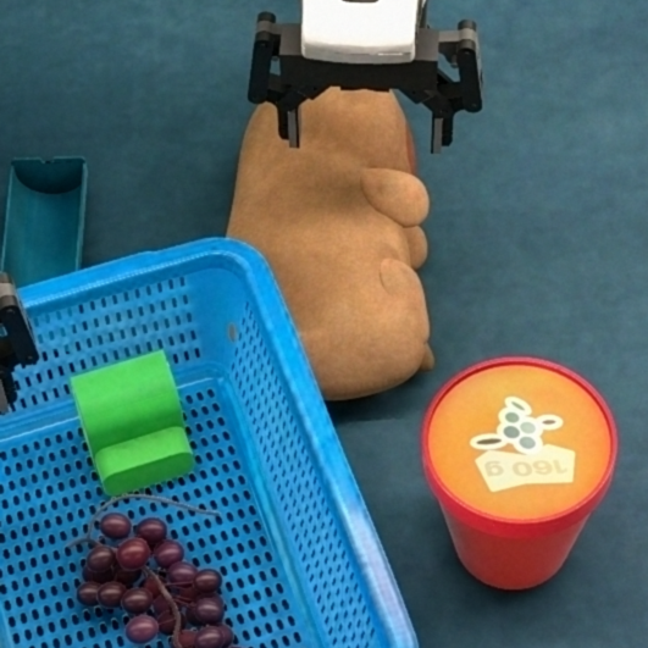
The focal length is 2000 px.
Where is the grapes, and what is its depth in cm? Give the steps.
Location: (99, 561)
Opposite edges: (76, 599), (217, 570)
Span in pixels = √((217 − 76)² + (599 − 570)²) = 144 px
Physical span ≈ 8.8 cm
Distance = focal length × physical span / span in pixels = 2000 × 8.8 / 144 = 122.2 cm
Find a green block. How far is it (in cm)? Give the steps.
Location: (150, 415)
Opposite edges: (115, 363), (152, 484)
Span in pixels = √((152 − 115)² + (484 − 363)²) = 127 px
Physical span ≈ 8.3 cm
Distance = focal length × physical span / span in pixels = 2000 × 8.3 / 127 = 130.7 cm
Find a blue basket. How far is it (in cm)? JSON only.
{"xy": [231, 289], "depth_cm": 130.2}
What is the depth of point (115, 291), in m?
1.283
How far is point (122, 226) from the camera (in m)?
1.434
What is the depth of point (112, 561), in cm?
123.3
